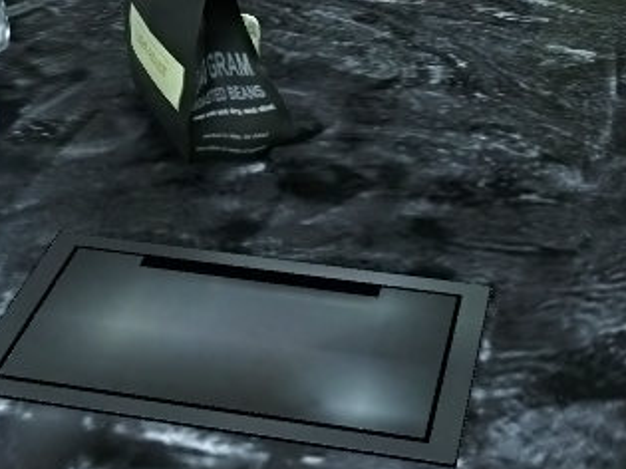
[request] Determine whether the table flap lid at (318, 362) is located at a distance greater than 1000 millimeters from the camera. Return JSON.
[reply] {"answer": false}
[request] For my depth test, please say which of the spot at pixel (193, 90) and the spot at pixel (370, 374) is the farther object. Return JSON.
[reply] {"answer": "spot at pixel (193, 90)"}
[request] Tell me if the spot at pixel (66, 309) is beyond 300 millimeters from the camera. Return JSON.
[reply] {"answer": true}
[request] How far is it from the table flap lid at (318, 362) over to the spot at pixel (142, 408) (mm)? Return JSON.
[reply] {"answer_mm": 84}
